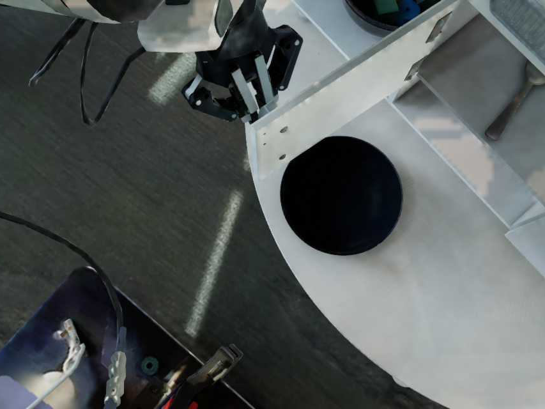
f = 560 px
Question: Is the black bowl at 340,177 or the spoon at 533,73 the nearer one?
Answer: spoon

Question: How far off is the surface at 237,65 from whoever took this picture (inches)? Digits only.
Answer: 20.8

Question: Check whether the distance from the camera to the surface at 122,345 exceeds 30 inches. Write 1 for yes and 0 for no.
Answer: 0

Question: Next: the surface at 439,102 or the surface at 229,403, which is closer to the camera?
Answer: surface at 229,403

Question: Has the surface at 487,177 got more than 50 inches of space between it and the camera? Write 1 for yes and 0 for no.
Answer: 0

